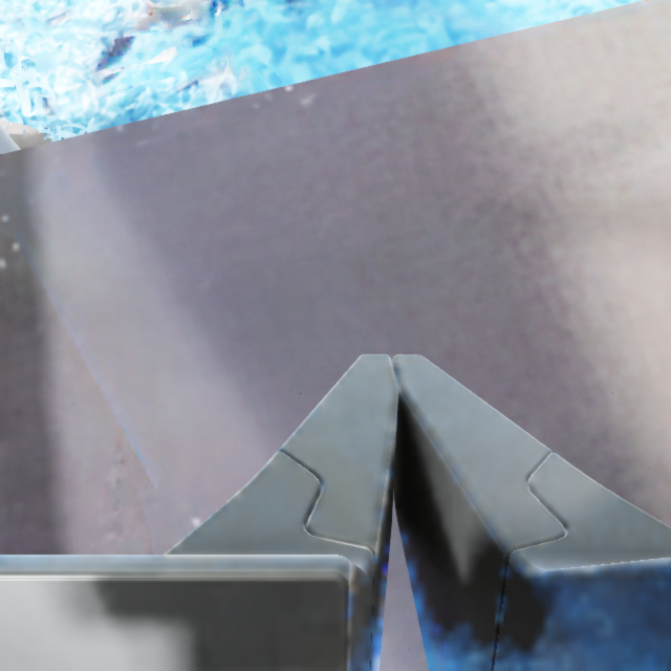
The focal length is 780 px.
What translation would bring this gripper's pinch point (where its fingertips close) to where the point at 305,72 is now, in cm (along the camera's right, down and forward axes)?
(-3.9, -29.0, 72.7)

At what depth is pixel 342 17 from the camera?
845 mm

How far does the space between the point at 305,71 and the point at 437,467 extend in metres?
0.817

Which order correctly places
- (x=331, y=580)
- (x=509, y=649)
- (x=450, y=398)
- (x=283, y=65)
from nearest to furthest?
(x=331, y=580) → (x=509, y=649) → (x=450, y=398) → (x=283, y=65)

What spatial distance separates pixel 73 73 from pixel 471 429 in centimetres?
89.3

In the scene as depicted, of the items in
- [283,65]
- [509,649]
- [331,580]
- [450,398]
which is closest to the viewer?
[331,580]

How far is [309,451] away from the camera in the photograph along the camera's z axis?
7.5 centimetres

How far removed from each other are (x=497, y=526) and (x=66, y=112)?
88.3 cm

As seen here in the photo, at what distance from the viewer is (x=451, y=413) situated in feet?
0.277

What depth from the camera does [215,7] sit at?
880mm

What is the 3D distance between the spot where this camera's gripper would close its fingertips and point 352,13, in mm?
819

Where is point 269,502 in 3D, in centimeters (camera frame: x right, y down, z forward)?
(-0.5, 1.4, 6.5)

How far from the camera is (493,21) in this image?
87.5 centimetres

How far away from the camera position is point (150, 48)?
0.864m

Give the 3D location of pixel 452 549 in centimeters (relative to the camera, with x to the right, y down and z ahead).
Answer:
(1.1, 2.0, 7.4)

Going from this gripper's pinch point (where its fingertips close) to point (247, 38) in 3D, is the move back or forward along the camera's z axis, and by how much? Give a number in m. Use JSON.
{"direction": "forward", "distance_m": 0.741}

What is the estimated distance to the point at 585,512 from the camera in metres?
0.064

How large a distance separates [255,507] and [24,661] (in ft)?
0.095

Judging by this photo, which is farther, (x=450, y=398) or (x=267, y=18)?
(x=267, y=18)

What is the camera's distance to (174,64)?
2.797ft

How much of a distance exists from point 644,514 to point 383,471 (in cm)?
2.2

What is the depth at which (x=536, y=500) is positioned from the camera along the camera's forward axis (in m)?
0.065

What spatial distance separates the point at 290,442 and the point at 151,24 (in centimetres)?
90.0

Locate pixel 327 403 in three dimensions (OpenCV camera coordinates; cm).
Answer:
(-0.1, 0.8, 8.7)

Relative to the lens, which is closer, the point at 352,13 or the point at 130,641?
the point at 130,641

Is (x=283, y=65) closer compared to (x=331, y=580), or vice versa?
(x=331, y=580)

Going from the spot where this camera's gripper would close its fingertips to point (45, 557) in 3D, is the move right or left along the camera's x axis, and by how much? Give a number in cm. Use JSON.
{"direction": "left", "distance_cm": 2.1}
